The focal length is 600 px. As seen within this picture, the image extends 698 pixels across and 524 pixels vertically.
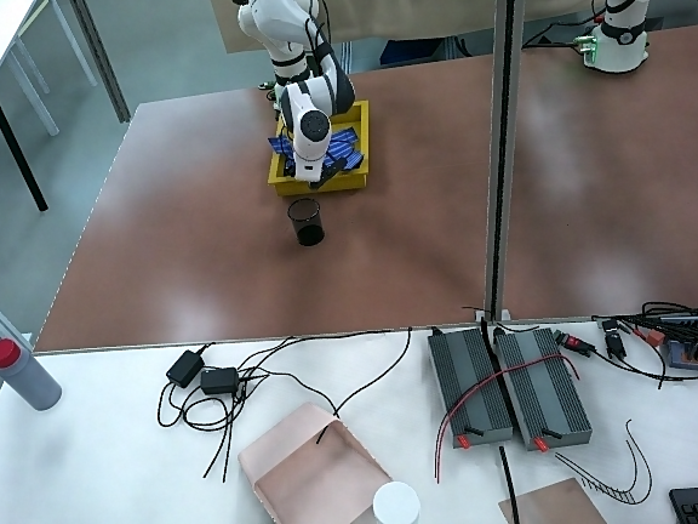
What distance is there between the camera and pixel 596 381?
4.210ft

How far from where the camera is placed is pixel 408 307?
1476mm

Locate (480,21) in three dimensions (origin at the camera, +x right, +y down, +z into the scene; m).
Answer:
(0.604, -1.112, 2.825)

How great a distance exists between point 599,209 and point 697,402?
1.837 ft

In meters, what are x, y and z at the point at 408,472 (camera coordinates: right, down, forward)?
(0.118, 0.418, 1.203)

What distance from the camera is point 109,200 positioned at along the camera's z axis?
1.945 metres

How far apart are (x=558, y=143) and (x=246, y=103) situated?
1.104m

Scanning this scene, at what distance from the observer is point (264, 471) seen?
46.38 inches

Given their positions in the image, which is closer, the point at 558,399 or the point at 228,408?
the point at 558,399

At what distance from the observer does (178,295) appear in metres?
1.611

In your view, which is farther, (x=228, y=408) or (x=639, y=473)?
(x=228, y=408)

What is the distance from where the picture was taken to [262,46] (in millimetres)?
2890

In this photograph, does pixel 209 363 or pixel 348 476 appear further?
pixel 209 363

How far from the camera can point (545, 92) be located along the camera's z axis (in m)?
1.982

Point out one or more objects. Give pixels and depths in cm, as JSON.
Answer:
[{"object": "grey flask", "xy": [36, 387], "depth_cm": 136.0}, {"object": "open box", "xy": [336, 482], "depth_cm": 118.3}, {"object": "hub", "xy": [681, 354], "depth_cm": 126.8}, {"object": "power supply", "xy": [545, 425], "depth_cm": 117.8}, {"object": "power brick", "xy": [186, 363], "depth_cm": 141.6}]

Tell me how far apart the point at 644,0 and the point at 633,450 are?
4.345ft

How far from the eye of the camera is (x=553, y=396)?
121.4 cm

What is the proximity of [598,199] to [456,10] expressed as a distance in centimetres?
152.5
